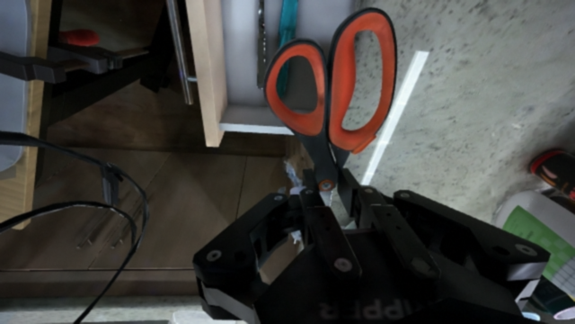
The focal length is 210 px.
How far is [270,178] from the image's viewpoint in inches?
41.02

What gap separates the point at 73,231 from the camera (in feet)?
2.331

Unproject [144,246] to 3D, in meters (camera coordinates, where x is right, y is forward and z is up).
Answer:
(-0.479, 0.693, -0.281)

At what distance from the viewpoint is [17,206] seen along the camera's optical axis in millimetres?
382

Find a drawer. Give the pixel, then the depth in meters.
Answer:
[225,62], 0.329 meters

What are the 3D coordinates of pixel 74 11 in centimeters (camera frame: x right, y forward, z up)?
(-87.3, 84.8, 61.5)

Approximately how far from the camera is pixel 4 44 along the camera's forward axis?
0.763 feet

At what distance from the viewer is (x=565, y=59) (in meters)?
0.231

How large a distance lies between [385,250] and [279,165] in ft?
3.492

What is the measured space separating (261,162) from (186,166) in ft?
1.256

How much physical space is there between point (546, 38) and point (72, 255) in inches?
44.03

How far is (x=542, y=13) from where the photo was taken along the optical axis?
0.204 meters

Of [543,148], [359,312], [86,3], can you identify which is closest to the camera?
[359,312]

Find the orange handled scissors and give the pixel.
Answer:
[315, 140]

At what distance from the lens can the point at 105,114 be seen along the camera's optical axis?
110.4cm

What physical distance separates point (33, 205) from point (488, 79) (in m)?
1.326

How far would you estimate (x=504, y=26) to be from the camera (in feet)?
0.683

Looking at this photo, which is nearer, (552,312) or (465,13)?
(465,13)
